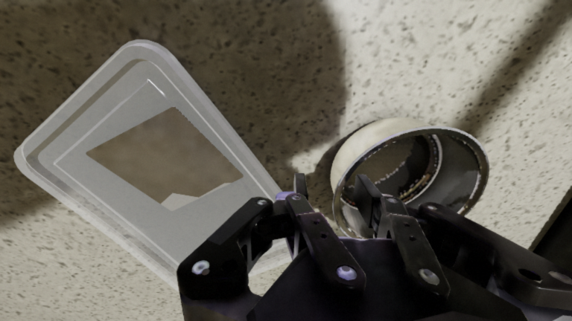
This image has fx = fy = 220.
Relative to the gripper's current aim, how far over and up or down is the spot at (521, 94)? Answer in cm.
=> 15.1 right / 6.5 up
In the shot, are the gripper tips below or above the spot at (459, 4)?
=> below
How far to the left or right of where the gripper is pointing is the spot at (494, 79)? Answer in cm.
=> 12.3 right
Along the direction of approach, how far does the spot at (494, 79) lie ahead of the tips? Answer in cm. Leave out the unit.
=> 2.3
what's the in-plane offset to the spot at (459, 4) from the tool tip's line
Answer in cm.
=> 7.7 right / 12.0 up
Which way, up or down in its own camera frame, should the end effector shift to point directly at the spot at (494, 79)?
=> up
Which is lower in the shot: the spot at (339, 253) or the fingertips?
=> the spot at (339, 253)
